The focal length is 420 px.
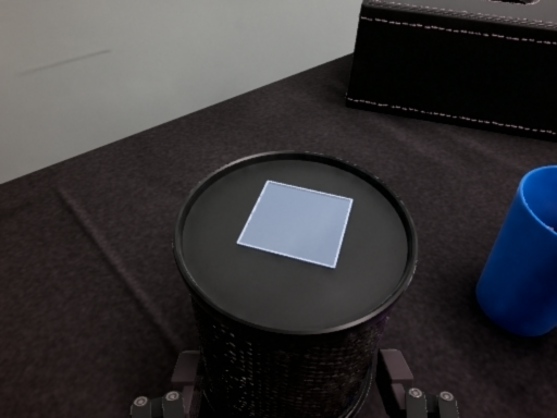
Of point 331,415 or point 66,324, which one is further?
point 66,324

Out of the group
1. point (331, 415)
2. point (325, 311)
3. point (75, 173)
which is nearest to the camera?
point (325, 311)

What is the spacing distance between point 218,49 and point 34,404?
589mm

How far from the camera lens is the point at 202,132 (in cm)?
37.2

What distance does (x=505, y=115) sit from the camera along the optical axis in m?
0.371

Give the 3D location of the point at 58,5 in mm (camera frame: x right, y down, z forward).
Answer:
(-264, -243, 507)

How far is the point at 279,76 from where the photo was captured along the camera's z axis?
0.796 m

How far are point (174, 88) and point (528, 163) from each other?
51.4 centimetres

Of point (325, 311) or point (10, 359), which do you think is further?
point (10, 359)

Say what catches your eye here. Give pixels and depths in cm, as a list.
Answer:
- black leather tissue box [470, 94]: 36.6 cm
- black mesh pen holder [242, 246]: 14.5 cm

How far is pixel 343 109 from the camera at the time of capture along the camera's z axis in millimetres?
406

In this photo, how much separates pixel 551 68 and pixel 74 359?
392 mm

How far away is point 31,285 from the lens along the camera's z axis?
0.255 meters

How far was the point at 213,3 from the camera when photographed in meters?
0.629

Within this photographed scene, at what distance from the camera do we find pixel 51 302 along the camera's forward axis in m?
0.247

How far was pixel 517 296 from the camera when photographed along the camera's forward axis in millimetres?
221

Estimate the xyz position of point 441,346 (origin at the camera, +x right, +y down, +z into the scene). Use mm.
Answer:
(90, 76, 235)

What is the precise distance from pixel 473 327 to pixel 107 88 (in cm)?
56.1
